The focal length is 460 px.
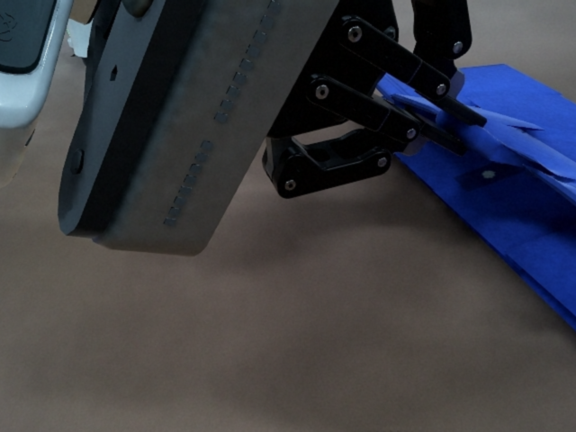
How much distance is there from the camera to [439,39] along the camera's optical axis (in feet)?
0.65

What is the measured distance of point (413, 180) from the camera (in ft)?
1.08

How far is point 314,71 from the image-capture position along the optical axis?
18.5 centimetres

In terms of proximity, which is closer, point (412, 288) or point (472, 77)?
point (412, 288)

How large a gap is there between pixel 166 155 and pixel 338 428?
152mm

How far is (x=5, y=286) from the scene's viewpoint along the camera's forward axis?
30.9 centimetres

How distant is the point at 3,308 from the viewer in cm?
29.2

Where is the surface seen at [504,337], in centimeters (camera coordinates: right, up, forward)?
(10.4, -5.9, 21.7)

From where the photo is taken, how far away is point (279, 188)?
20.9 centimetres

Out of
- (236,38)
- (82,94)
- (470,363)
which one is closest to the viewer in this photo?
(236,38)

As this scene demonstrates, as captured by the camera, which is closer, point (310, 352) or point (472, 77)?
point (310, 352)

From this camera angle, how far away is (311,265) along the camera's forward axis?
10.93 inches

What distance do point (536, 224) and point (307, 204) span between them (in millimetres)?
147

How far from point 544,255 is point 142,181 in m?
0.22

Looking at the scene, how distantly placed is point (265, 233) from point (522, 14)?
0.48m

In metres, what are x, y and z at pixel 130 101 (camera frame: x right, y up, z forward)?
(-0.030, 0.022, 0.087)

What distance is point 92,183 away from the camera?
0.10 meters

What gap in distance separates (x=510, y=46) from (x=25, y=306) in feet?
1.70

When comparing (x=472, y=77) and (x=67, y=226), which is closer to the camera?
(x=67, y=226)

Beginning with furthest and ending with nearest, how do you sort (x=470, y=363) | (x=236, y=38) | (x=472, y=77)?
(x=472, y=77) → (x=470, y=363) → (x=236, y=38)

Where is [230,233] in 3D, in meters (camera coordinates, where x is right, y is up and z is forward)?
(-0.039, -0.012, 0.315)

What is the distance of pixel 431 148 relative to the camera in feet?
1.12

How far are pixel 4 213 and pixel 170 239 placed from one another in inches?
13.47
